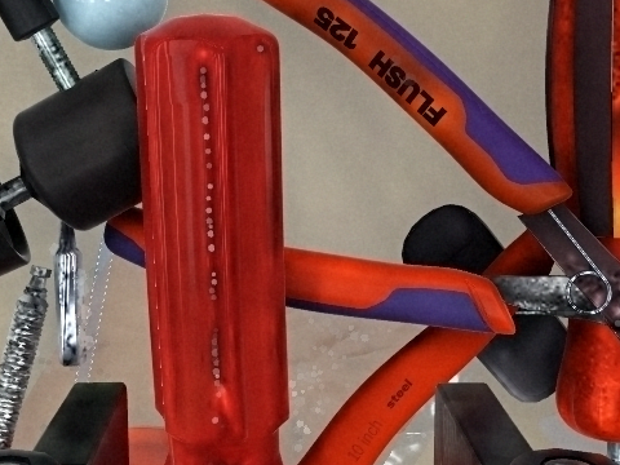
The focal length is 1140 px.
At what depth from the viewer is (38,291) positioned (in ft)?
0.827

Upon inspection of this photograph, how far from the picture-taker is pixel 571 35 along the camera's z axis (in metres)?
0.230

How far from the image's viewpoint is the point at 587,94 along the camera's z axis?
0.228m

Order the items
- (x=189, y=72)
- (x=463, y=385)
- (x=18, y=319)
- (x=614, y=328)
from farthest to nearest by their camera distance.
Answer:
(x=18, y=319) → (x=614, y=328) → (x=189, y=72) → (x=463, y=385)

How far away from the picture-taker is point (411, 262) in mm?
252

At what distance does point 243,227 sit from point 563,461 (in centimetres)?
10.9

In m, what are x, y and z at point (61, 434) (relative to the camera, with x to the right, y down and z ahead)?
(-0.029, 0.024, 0.132)

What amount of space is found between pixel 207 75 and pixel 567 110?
0.076m

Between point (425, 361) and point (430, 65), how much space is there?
0.205 ft

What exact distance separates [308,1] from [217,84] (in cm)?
4.2

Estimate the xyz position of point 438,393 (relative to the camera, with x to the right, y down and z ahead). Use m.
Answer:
(0.017, 0.022, 0.155)

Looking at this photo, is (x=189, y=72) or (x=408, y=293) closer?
(x=189, y=72)

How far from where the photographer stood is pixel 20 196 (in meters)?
0.238

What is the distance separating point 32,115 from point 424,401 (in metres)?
0.102

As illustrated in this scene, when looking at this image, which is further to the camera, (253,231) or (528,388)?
(528,388)

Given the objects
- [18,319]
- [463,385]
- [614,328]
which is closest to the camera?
[463,385]

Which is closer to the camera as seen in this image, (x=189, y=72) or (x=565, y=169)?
(x=189, y=72)

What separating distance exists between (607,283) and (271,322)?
66 mm

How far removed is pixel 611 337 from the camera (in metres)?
0.234

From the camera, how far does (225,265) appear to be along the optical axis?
0.695 ft

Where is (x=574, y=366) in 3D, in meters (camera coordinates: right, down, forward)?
(0.055, 0.028, 0.240)

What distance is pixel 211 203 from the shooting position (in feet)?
0.690

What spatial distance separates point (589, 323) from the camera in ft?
0.776
